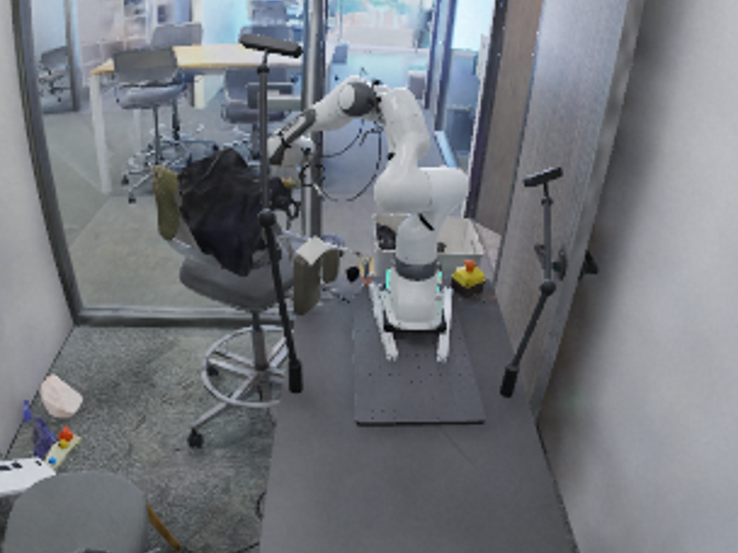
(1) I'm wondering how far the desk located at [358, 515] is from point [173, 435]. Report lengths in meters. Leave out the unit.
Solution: 1.49
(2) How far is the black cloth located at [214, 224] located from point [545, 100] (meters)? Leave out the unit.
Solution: 1.30
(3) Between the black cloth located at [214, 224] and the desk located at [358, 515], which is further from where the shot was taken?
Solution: black cloth
